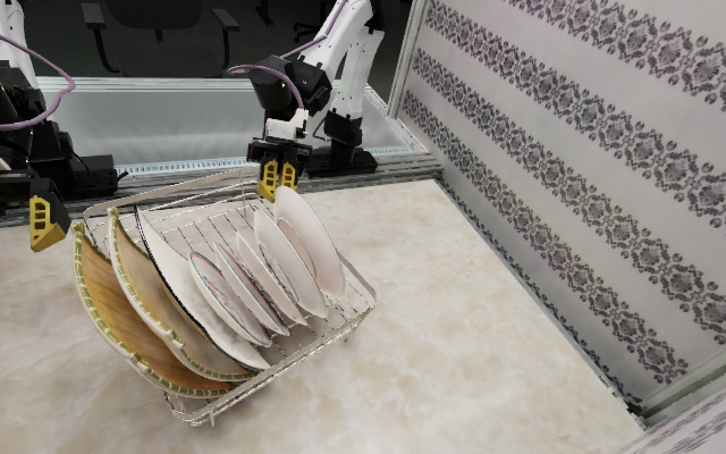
How much deeper does the white patterned plate seen at (272,245) sit in the image than the silver wire dish rack seen at (216,404)? In millimetres, please. Answer: 94 millimetres.
How much deeper does the spot at pixel (606,260) sit in the image than the spot at pixel (507,447)? In millimetres, please. Answer: 152 millimetres.
How much deeper does the spot at pixel (446,209) sit in the image than the spot at pixel (649,371)? In millimetres, please. Answer: 297 millimetres.
How much deeper does the spot at pixel (528,373) sit in the image than the spot at pixel (440,442)? In millimetres, please. Answer: 110 millimetres.
The spot at pixel (584,51) is how far from the camera? In millimetres, please. Answer: 702 millimetres.
What's the spatial distance between the white patterned plate seen at (272,245) and the spot at pixel (507,447)? In millimetres, please. Answer: 460 millimetres.
